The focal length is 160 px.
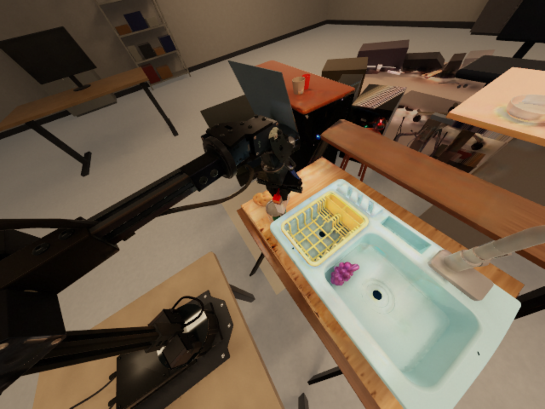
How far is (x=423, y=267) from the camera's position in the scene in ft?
1.016

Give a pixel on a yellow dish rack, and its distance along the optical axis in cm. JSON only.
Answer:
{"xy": [352, 215], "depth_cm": 39.8}

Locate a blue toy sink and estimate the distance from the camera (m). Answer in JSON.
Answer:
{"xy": [421, 369], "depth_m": 0.262}

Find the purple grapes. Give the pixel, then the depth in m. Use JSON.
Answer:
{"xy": [344, 272], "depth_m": 0.343}

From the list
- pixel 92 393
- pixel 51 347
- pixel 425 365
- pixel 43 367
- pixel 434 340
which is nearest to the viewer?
pixel 51 347

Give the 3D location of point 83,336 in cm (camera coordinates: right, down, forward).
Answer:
(-19.3, 13.4, 16.2)

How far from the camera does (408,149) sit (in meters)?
0.477

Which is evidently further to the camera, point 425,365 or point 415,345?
point 415,345

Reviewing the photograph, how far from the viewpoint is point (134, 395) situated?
0.961 ft

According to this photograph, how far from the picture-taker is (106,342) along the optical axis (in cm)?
17.4

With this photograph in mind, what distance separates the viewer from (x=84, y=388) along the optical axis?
35.5cm

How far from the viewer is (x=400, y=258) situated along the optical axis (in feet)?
1.110

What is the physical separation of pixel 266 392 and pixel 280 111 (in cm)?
100.5

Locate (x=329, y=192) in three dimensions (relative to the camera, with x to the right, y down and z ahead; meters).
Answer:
(0.155, -0.034, 0.433)

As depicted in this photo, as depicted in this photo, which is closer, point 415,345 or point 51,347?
point 51,347

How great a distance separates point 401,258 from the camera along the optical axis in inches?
13.25

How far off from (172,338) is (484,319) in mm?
519

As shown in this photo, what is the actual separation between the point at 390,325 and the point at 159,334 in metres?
0.413

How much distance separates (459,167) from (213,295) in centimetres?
203.3

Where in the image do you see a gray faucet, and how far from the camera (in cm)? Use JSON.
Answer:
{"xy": [467, 259], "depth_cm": 26.3}

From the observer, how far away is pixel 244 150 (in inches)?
7.48
